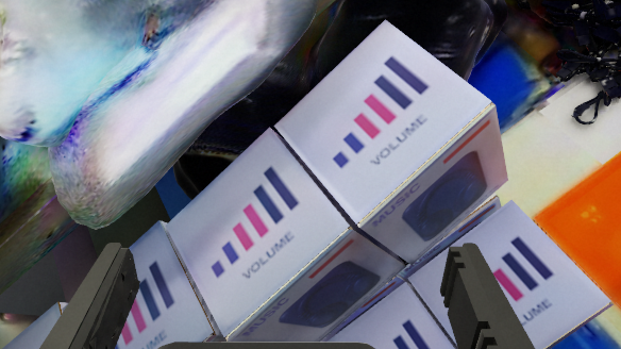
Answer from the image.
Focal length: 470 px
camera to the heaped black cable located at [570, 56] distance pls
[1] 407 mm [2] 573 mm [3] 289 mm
2
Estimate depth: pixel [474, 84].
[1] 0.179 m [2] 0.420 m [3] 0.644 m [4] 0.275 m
3
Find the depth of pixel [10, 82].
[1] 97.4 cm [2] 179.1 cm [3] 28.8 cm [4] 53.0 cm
3
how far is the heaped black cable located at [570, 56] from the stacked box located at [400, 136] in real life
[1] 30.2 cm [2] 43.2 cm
2
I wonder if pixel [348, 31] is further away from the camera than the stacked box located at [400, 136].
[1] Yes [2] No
1
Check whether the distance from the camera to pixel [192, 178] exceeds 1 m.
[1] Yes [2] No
2
